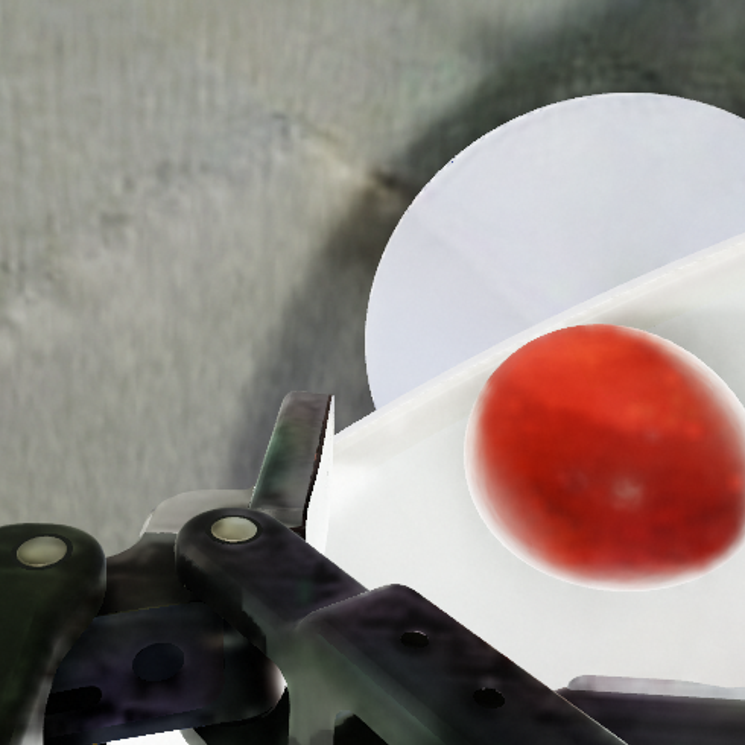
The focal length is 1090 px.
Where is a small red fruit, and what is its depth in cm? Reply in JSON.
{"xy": [615, 466], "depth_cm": 15.5}
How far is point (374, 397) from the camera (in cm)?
134.6
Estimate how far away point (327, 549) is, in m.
0.210
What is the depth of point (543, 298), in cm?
130.0
